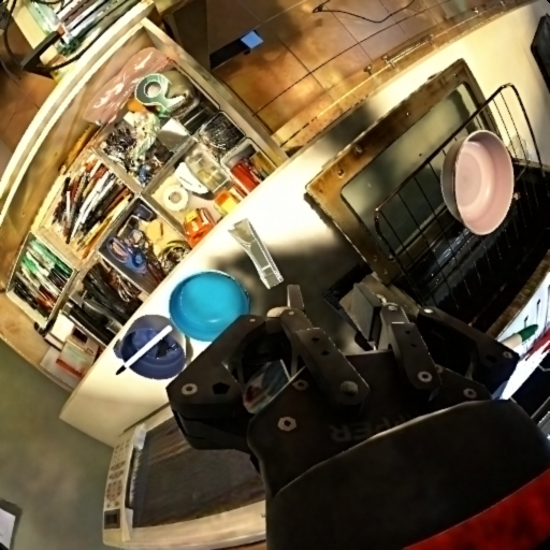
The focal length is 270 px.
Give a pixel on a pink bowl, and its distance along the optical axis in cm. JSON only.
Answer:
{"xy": [465, 168], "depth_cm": 23.8}

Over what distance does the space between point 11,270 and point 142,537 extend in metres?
0.681

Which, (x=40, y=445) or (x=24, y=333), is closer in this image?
(x=40, y=445)

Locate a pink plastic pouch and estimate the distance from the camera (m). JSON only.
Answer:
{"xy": [115, 101], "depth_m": 0.342}

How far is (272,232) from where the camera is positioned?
1.234 ft

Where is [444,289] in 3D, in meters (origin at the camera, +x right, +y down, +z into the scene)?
(0.300, 0.026, 0.407)

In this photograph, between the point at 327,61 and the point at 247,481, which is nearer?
the point at 247,481

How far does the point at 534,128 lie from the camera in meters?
0.371

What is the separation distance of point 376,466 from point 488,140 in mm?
334

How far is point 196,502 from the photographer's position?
245 millimetres

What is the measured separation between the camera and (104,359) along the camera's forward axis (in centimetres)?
41.1

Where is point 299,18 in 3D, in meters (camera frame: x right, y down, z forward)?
(0.120, -1.268, 0.879)

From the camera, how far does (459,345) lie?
0.317 feet

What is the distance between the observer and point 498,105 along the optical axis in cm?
33.8

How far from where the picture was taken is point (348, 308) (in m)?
0.385

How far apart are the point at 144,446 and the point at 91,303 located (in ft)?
1.091

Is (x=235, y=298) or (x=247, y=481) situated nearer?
(x=247, y=481)

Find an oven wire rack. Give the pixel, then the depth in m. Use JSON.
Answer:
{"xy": [386, 201], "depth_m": 0.243}

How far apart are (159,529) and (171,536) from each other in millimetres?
35

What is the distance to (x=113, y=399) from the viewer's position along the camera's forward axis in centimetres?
45.6
